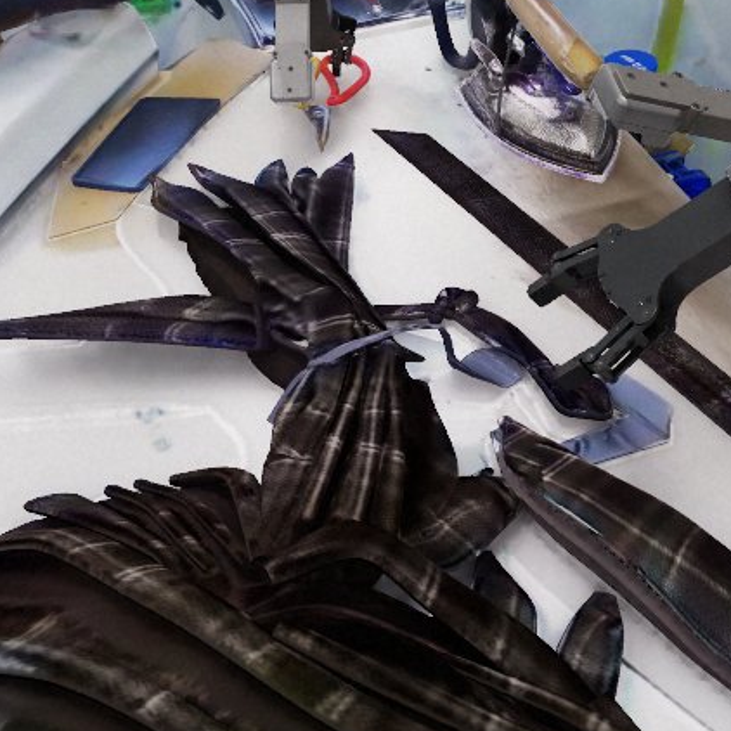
### Which one's nearer, the clothes iron at pixel (x=544, y=75) or the point at (x=255, y=12)? Reply in plain English.
The clothes iron at pixel (x=544, y=75) is closer to the camera.

### Which lies at the greater depth: the point at (x=125, y=560) or the point at (x=239, y=66)? Reply in plain English.
The farther one is the point at (x=239, y=66).

### What is the direct line distance between the point at (x=125, y=560) and the clothes iron at pixel (x=544, y=75)? Measure in centimeters. Reply in plain English.
I'd say 73.1 centimetres.

### Is the point at (x=350, y=574) nearer than 37 centimetres to the camera or not? (yes/no)
No

